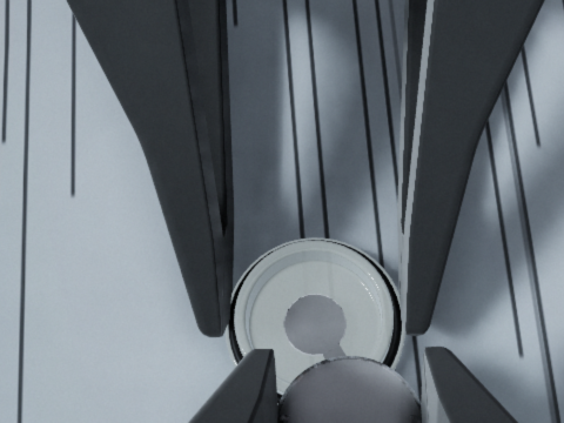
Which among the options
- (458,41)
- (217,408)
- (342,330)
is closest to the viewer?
(217,408)

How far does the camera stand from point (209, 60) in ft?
0.494

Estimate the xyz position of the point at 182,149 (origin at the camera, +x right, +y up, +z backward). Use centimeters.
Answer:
(-1.3, 0.8, -12.2)

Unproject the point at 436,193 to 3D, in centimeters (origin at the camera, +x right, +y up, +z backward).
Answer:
(2.1, 0.2, -12.3)

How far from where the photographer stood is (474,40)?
0.112 metres

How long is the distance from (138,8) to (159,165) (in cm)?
2.2

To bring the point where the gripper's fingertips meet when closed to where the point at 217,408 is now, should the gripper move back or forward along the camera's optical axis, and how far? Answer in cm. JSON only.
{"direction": "back", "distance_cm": 2.4}

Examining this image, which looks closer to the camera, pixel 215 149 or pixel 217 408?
pixel 217 408

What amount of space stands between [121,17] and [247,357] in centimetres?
4.5

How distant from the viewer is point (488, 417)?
8.7 cm

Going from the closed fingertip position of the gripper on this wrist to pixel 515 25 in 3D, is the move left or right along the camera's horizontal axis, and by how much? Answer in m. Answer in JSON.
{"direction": "right", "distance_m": 0.020}

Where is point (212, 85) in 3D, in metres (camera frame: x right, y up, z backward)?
(-0.012, 0.021, -0.150)

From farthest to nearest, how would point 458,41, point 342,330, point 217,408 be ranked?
point 342,330, point 458,41, point 217,408

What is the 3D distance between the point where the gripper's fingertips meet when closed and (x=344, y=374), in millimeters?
2

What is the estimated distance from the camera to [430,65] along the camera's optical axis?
0.114 metres

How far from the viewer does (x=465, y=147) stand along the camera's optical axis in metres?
0.119

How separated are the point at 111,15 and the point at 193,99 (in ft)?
0.049

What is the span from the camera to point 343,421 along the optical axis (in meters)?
0.116

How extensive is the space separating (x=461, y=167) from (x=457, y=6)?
0.073 ft

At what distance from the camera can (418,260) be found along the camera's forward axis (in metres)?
0.128

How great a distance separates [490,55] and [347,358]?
0.043 meters

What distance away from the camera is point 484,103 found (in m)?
0.116

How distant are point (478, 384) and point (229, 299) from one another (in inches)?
2.34

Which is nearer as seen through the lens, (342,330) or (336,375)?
(336,375)

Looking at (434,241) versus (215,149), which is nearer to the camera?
(434,241)

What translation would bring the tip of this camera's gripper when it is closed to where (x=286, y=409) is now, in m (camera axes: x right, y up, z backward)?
(-0.008, -0.003, -0.001)

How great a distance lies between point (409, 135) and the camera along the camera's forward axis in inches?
5.73
